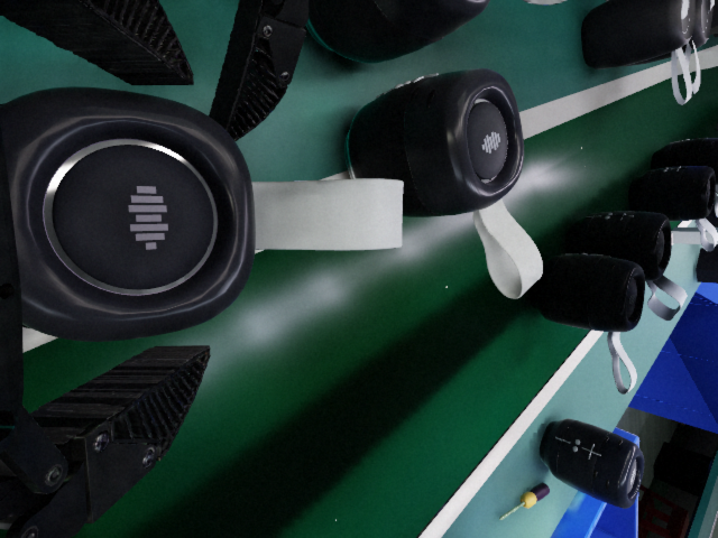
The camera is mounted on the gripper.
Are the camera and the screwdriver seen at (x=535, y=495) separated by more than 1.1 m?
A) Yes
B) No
B)
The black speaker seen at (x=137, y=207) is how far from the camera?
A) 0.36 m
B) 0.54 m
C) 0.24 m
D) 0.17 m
D)
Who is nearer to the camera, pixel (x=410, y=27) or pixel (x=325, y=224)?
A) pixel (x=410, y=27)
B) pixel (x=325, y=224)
B)
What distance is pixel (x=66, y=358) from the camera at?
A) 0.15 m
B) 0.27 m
B)
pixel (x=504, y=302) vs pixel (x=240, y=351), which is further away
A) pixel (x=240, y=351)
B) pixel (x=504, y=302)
B)
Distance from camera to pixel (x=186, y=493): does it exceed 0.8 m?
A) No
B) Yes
A)
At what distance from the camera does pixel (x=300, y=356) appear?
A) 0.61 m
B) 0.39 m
B)
